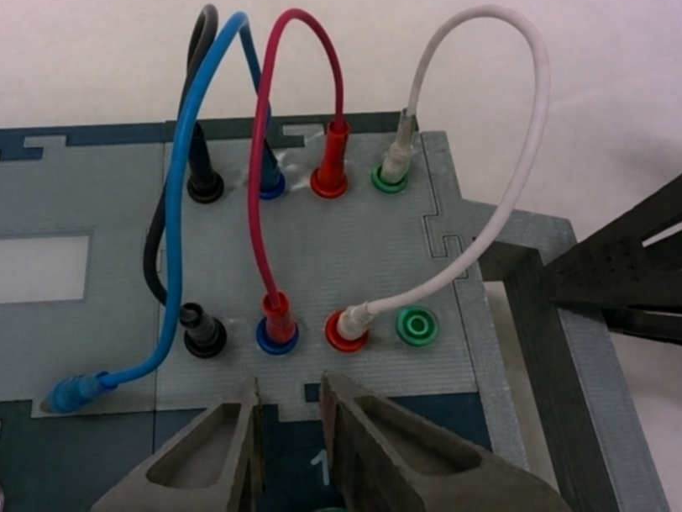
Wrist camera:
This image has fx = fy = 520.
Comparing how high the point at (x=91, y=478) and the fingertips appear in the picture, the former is lower.
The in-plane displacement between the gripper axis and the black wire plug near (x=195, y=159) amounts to 27 mm to the left and 53 mm up.
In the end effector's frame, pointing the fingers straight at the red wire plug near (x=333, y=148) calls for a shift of 18 mm to the right and 57 mm up.
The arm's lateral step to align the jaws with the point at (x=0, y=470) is 83 mm to the left.
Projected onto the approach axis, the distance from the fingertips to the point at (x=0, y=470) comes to 7 mm.
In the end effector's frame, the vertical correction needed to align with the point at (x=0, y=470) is 28 mm down.
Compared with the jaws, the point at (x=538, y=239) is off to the right.
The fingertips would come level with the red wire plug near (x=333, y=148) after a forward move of 53 mm.
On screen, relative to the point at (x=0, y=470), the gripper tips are higher.
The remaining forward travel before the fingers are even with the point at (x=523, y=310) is 54 mm.
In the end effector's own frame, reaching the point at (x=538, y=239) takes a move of 93 mm to the right, 24 mm up and 53 mm forward.
